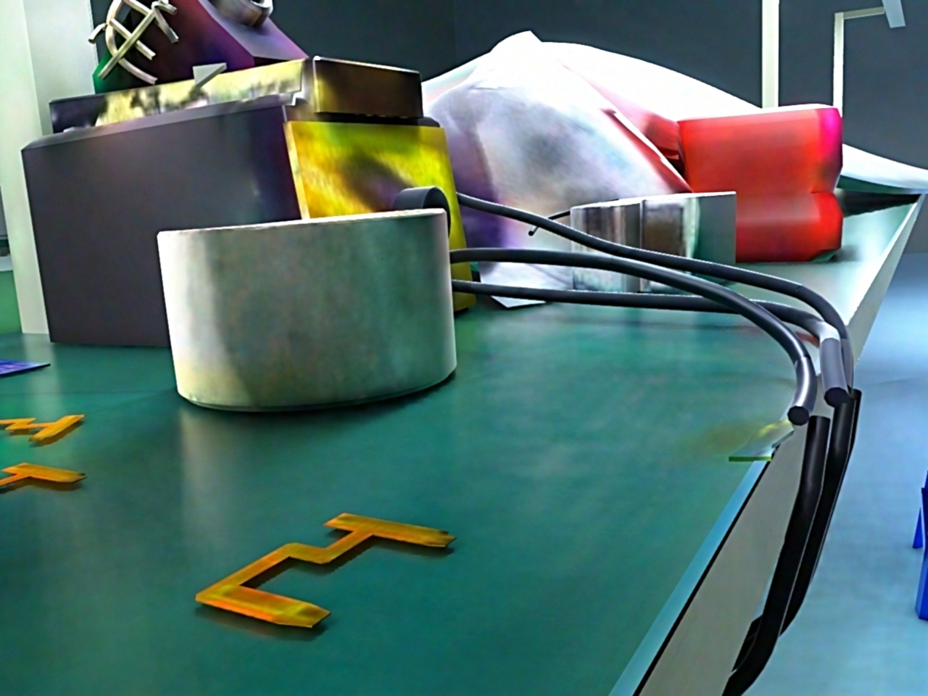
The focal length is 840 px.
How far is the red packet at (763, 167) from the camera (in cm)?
51.8
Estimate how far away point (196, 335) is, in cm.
23.2
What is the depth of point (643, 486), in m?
0.157
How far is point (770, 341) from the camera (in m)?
0.285
